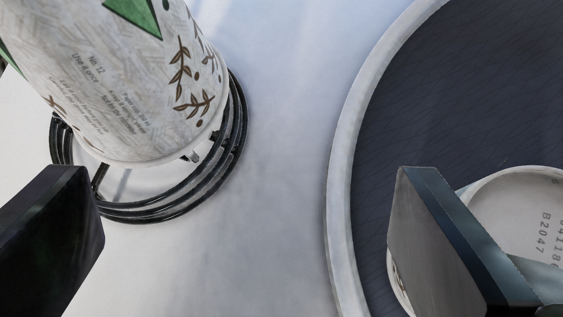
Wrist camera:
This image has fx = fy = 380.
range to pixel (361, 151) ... 10.8 in
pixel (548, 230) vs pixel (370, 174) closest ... pixel (548, 230)
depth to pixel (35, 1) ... 4.3 in
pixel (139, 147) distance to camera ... 7.0 in
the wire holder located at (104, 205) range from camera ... 11.1 in
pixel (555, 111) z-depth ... 10.2 in
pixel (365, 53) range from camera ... 12.7 in
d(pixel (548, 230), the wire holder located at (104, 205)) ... 10.6 in
